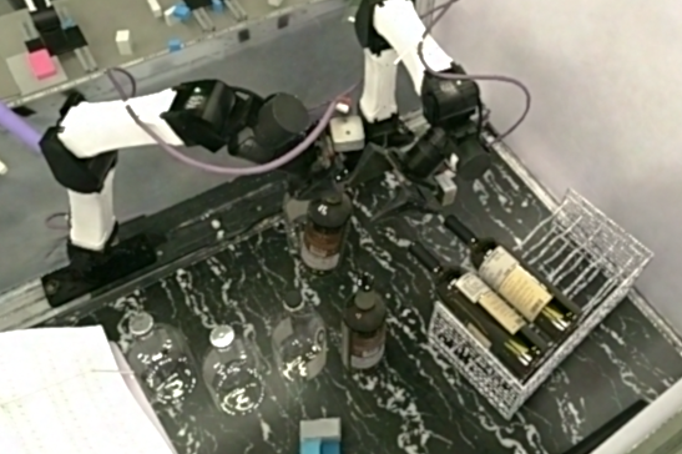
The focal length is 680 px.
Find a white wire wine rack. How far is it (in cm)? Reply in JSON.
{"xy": [475, 346], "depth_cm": 113.9}
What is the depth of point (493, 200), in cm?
148.3
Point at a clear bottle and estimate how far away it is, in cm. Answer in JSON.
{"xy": [231, 378], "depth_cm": 104.7}
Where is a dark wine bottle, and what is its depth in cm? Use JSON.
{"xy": [331, 225], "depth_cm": 109.0}
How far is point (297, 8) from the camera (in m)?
1.83
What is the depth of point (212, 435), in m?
1.14
